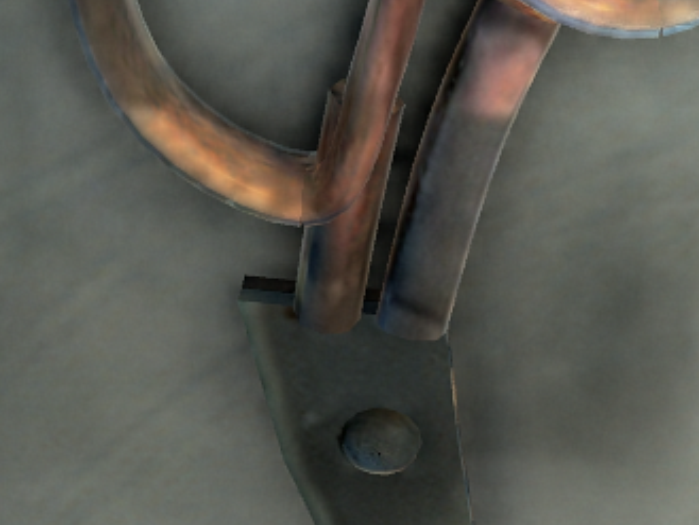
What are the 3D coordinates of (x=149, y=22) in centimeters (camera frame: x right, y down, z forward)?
(-2.2, -2.7, 12.7)

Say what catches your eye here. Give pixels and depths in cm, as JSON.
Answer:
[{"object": "scissors", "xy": [396, 477], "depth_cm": 15.2}]

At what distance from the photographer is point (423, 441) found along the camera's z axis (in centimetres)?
14.8

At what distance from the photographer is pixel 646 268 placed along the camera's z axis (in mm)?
138

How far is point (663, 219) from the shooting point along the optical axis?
0.441 feet

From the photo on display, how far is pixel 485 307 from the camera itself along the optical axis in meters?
0.143

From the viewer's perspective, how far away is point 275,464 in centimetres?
16.1

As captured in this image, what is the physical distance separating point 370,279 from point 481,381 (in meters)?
0.022

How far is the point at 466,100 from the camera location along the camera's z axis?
119mm

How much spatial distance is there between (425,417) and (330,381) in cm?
1.4

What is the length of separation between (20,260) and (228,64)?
4.0 centimetres

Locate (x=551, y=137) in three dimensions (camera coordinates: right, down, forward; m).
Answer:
(0.023, -0.015, 0.130)

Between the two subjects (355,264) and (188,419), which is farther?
(188,419)

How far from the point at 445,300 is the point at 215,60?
0.038 m

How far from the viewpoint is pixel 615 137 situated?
0.424 feet

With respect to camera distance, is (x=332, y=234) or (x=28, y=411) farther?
(x=28, y=411)

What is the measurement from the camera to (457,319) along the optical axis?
145mm
